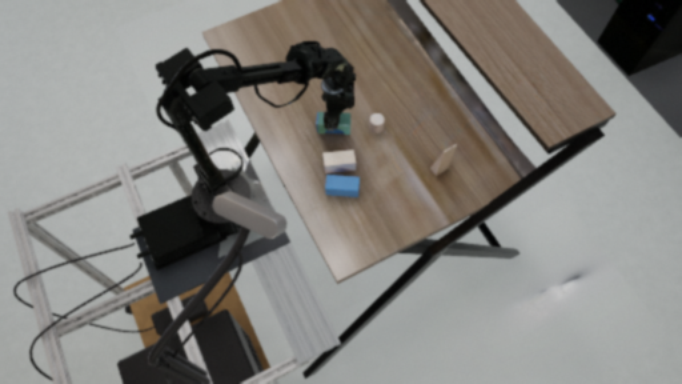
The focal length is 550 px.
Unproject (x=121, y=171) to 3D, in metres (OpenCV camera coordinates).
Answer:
(-0.429, -0.040, 1.084)

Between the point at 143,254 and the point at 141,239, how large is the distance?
5.7 centimetres

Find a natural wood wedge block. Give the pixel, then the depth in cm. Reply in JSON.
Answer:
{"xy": [441, 160], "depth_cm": 100.6}

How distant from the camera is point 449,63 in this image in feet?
3.829

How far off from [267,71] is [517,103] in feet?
1.504

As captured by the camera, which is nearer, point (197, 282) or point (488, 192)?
point (197, 282)

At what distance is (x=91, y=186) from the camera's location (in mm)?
1086

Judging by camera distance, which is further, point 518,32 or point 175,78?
point 518,32

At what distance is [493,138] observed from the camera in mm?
1085

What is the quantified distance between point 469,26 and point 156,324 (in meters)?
1.064

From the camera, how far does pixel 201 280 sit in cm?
97.4

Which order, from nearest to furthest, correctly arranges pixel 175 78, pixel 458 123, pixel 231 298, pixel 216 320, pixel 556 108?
pixel 175 78 → pixel 556 108 → pixel 458 123 → pixel 216 320 → pixel 231 298

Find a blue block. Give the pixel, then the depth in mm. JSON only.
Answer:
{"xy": [350, 188], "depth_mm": 1018}

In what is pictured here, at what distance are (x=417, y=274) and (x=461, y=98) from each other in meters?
0.373

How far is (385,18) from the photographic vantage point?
123.3 centimetres

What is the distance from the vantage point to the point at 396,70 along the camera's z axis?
1171 millimetres

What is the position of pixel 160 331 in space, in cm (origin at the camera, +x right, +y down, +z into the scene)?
(-47.1, 36.3, 144.6)

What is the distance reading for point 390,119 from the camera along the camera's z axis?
3.666 ft

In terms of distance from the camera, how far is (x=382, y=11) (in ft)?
4.074
